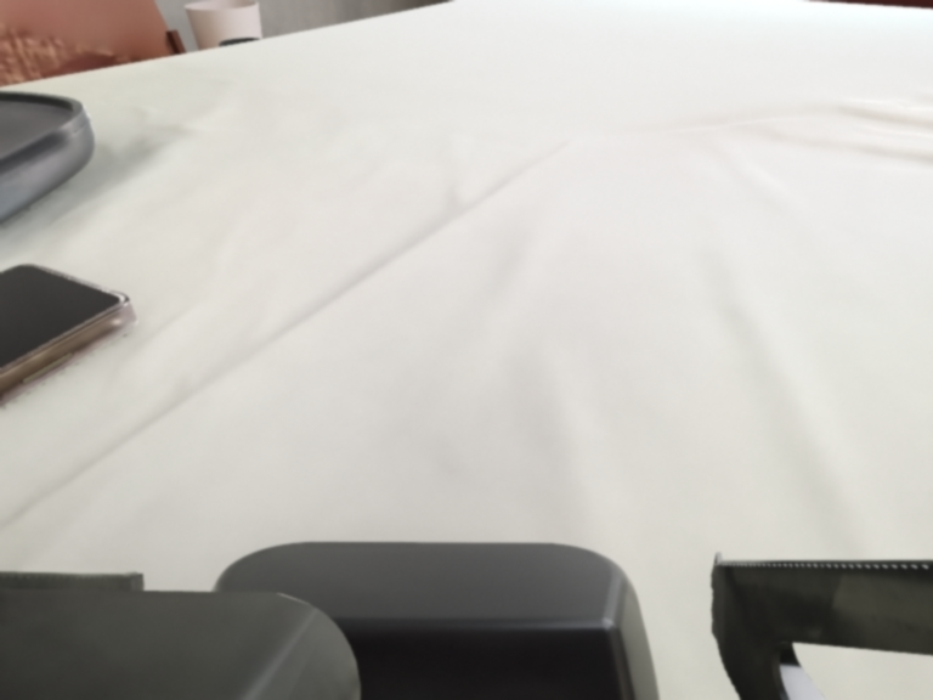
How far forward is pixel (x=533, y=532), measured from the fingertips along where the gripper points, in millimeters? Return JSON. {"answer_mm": 88}
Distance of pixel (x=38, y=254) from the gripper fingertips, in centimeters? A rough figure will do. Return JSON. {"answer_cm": 35}
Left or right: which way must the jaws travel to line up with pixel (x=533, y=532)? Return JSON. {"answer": "right"}
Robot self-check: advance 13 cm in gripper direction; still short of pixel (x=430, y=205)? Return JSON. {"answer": true}
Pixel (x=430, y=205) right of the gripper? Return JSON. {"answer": false}
